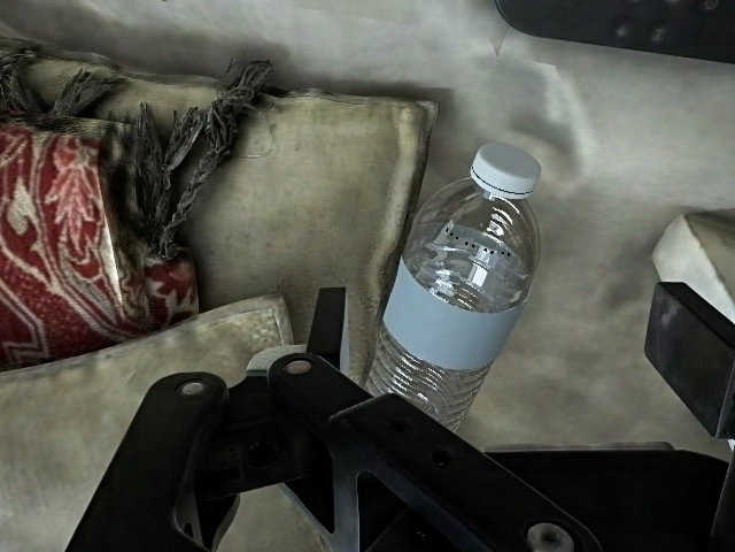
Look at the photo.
In camera coordinates, the spot at pixel x=254, y=258 has a depth of 26.8 centimetres.
The spot at pixel x=308, y=202 and the spot at pixel x=215, y=474 sit about 16.4 centimetres from each other.
From the viewpoint of this photo, the spot at pixel x=416, y=516 is 8.3 centimetres away.
From where the picture was taken, the spot at pixel x=308, y=202 is about 26.4 centimetres away.
As far as I can tell, the spot at pixel x=314, y=490 is 11.7 centimetres from the camera.
As far as I can tell, the spot at pixel x=705, y=346 is 13.4 centimetres from the camera.
The straight-line distance between the spot at pixel x=705, y=346 and the spot at pixel x=314, y=490 is 8.8 centimetres.
The depth of the spot at pixel x=215, y=474 is 11.4 centimetres.
